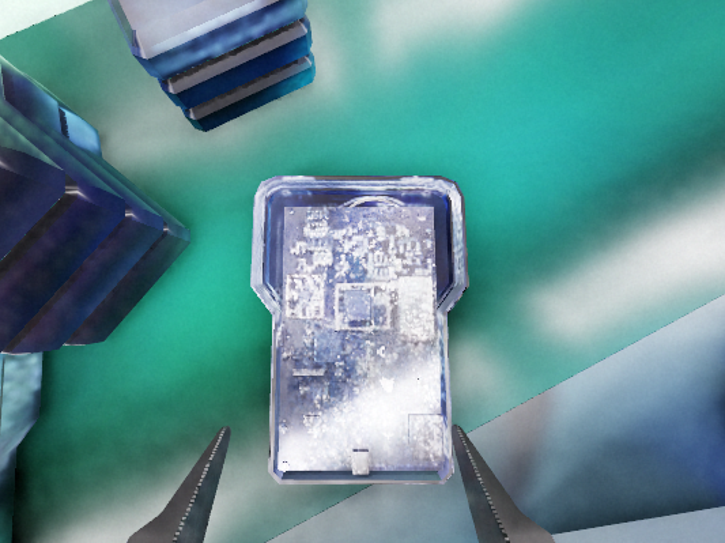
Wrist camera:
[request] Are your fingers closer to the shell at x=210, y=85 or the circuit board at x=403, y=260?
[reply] The circuit board, it's closer.
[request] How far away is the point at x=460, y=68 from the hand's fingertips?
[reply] roughly 0.207m
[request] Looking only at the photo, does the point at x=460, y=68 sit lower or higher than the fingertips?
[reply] In the photo, the point at x=460, y=68 appears higher than the fingertips.
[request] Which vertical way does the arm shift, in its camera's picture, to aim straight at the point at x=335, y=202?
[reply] Up in the wrist-cam view.
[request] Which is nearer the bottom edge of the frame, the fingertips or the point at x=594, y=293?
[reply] The fingertips are nearer the bottom of the frame than the point at x=594, y=293.
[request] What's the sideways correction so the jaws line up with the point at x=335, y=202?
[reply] 0.003m to the left.
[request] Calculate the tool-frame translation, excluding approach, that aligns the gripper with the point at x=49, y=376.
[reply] Go 0.160m to the left and 0.020m down.
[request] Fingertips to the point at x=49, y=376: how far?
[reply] About 0.165m from the point at x=49, y=376.
